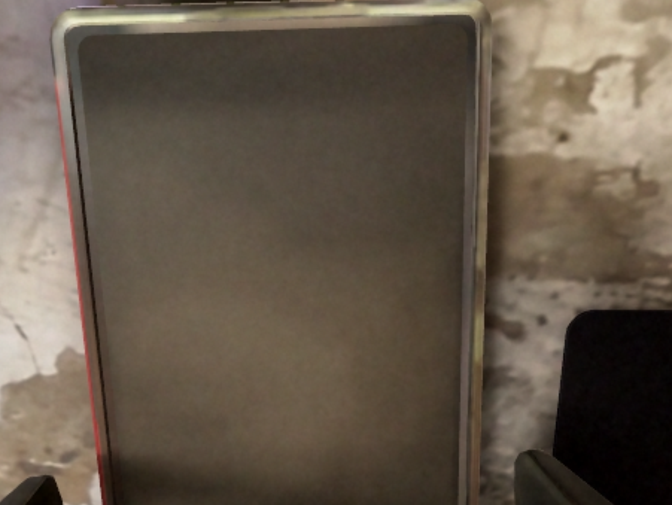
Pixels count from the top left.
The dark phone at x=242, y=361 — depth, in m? 0.10 metres
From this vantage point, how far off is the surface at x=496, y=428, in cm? 13 centimetres
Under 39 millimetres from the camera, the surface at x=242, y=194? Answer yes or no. No
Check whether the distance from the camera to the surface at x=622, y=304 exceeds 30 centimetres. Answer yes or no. No
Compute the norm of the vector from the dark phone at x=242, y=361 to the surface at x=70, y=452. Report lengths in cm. 6 centimetres
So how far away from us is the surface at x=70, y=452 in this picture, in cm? 12 centimetres
